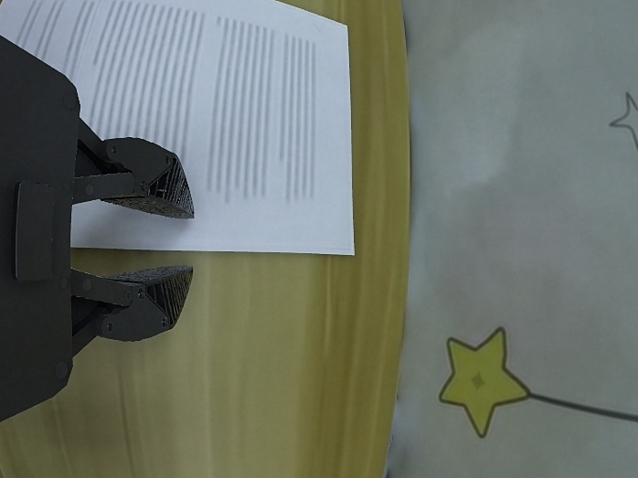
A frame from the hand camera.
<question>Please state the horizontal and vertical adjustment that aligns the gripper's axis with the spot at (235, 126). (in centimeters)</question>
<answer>right by 2 and up by 8</answer>
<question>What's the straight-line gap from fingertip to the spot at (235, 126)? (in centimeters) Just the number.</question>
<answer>9</answer>
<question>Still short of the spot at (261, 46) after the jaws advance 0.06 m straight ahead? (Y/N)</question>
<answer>N</answer>
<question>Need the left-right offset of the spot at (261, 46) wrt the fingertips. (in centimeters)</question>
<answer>right by 4</answer>
